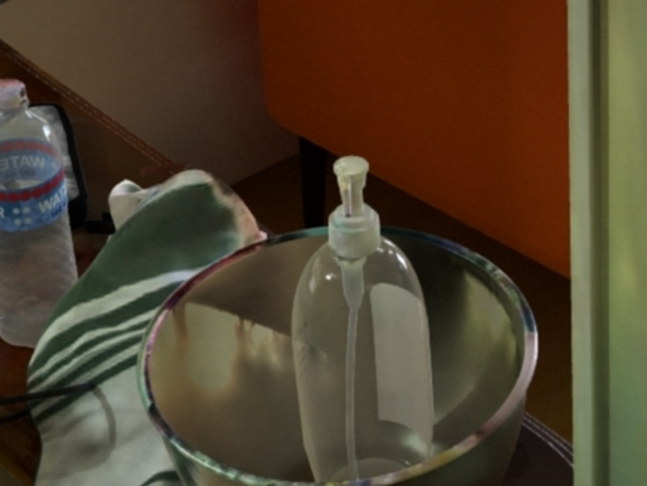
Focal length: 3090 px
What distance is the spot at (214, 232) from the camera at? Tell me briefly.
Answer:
Close to 2.12 m.
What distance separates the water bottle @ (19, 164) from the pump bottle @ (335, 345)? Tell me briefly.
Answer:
The distance is about 0.32 m.
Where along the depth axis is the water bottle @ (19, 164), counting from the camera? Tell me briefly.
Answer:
2.10 m, roughly.
